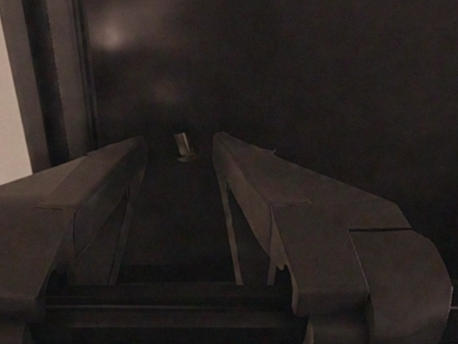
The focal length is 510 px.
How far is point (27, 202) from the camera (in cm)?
9.9
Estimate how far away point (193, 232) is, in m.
0.205
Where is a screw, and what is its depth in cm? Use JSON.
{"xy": [179, 137], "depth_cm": 17.4}
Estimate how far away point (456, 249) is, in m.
0.213
